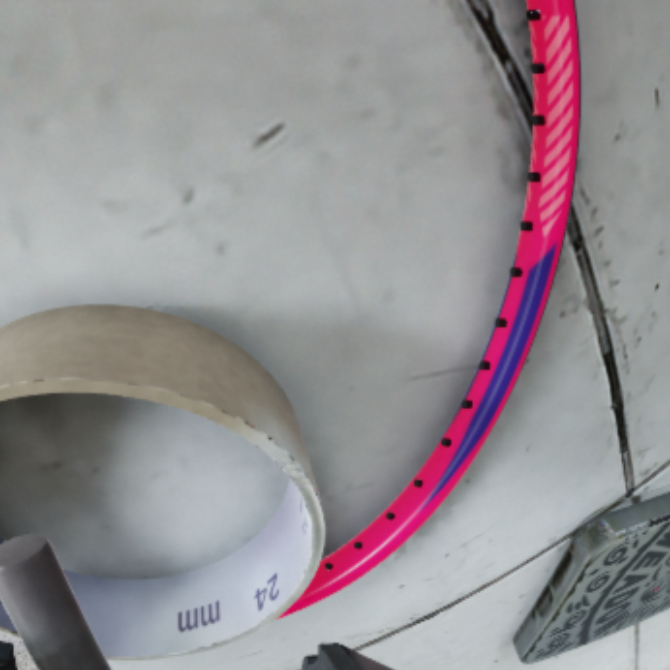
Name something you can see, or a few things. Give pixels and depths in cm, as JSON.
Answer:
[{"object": "grey phone", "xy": [574, 607], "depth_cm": 17.2}, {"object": "masking tape roll", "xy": [196, 601], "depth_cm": 12.5}]

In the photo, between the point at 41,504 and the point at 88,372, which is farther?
the point at 41,504

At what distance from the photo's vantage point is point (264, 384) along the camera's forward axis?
100mm

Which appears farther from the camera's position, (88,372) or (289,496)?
(289,496)

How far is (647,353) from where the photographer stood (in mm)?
136

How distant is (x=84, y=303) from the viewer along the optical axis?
0.302 ft

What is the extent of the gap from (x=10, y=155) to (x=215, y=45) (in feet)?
0.124

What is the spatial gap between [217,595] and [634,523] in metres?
0.129

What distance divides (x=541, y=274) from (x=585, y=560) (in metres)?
0.109

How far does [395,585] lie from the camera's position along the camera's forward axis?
15.6cm

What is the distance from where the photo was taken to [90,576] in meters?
0.127

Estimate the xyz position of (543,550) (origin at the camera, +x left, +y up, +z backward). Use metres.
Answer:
(-0.070, -0.068, -0.168)

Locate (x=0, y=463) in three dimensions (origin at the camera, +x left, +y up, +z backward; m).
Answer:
(0.070, -0.030, -0.105)

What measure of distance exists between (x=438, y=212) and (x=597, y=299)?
0.049m

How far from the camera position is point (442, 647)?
18.7 centimetres

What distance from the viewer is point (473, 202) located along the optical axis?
0.102 metres

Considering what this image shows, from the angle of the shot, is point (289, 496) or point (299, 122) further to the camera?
point (289, 496)

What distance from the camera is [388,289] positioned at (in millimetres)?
106
